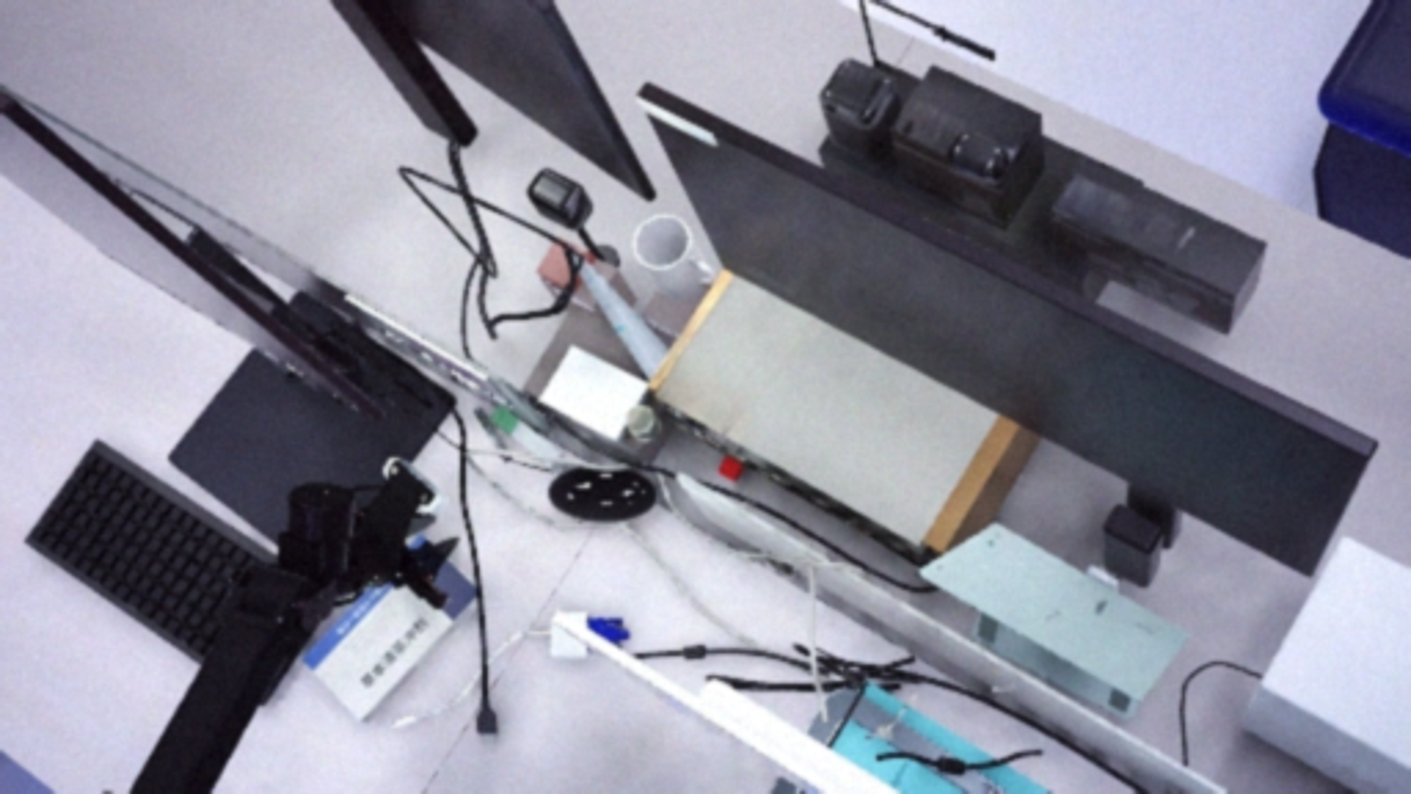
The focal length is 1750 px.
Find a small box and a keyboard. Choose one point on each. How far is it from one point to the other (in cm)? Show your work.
Small box: at (569, 390), depth ≈ 183.9 cm
Keyboard: at (174, 580), depth ≈ 191.0 cm
Difference across the image ≈ 48.1 cm
Depth difference = 191.0 - 183.9 = 7.1 cm
Distance = √(difference across the image² + depth difference²) = √(48.1² + 7.1²) = 48.6 cm
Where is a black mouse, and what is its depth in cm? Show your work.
Location: (591, 505)
Edges: (548, 492), (658, 499)
Size in pixels = √((658 - 548)² + (499 - 492)²) = 110 px
True size ≈ 11.6 cm
Depth = focal length · true size / size in pixels = 1750 · 11.6 / 110 = 184.5 cm
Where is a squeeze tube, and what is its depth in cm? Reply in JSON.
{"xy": [640, 340], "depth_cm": 181.4}
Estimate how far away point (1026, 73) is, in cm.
275.8
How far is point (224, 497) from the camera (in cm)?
195.1
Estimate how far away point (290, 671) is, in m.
1.875
